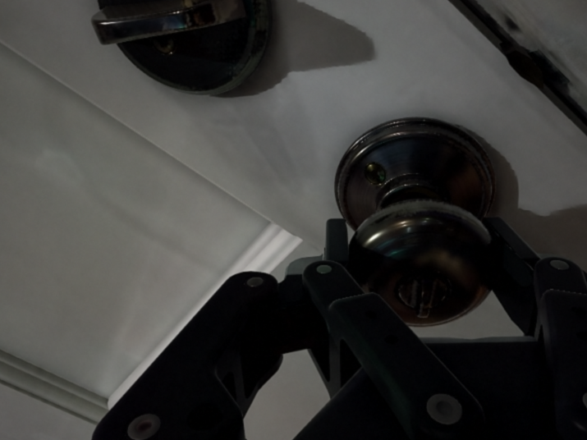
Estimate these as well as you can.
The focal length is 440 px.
Q: Given 6 cm, is point (113, 19) nearer the camera than that? (Y/N)
A: N
Q: Could you estimate how much farther point (14, 351) is from the camera than point (28, 36)?
A: about 18.7 cm
Q: what depth is point (193, 139) at
A: about 19.7 cm
